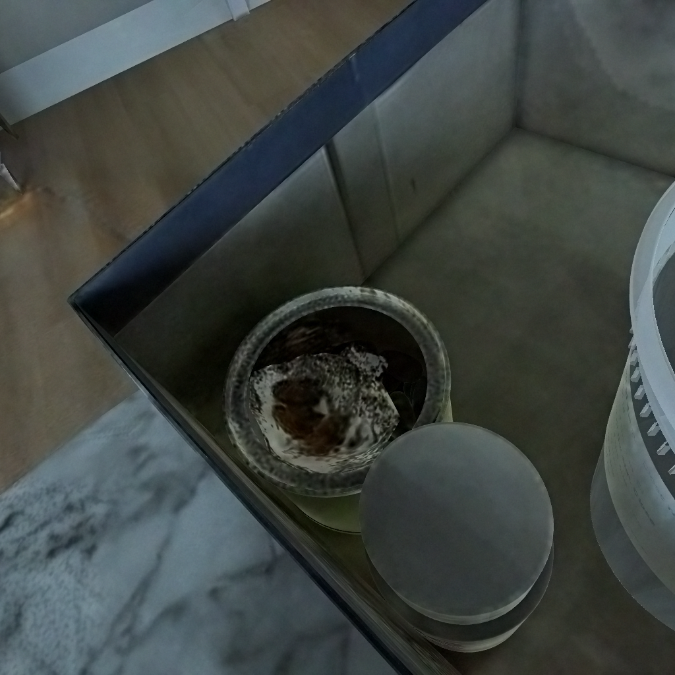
* **closer: point (134,234) or point (244,492):** Point (244,492)
* **point (49,663) minus point (662,532) depth:** 0.098 meters
* **distance from point (662,532) to point (134,234):** 1.602 meters
* **distance camera to point (366,141):** 0.237 meters
* **Distance (point (133,598), point (49,663)):** 0.041 meters
* **point (199,161) rearward offset from point (133,598):** 1.431 meters
